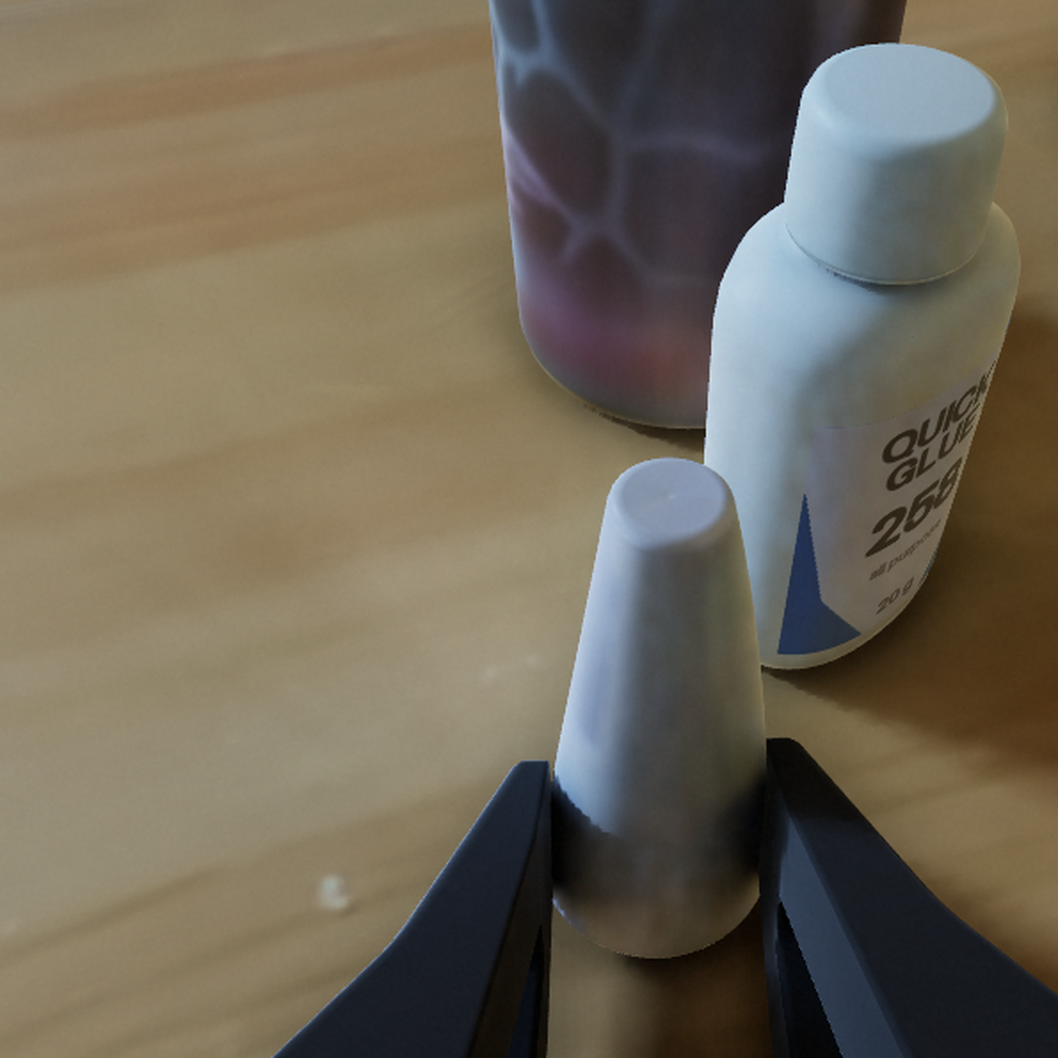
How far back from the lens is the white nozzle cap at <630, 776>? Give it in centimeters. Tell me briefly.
The estimated depth of the white nozzle cap at <630, 776> from the camera is 9.8 cm.
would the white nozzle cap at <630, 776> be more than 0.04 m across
no
